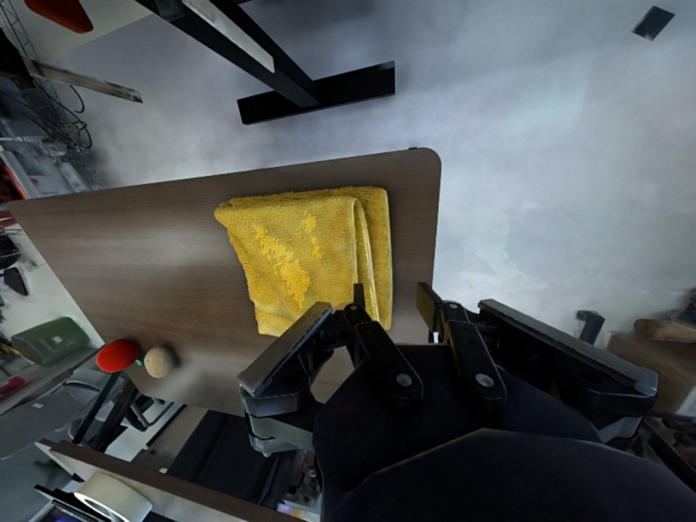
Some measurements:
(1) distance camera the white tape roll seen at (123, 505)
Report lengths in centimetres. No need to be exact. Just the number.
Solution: 31
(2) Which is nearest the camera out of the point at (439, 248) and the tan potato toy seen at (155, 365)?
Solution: tan potato toy seen at (155, 365)
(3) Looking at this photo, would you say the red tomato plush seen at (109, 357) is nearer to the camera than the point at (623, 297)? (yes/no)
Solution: yes
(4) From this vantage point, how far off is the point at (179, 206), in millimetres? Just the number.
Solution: 245
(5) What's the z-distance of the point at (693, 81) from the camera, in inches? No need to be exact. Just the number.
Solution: 22
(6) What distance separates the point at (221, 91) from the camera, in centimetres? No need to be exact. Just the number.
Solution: 84
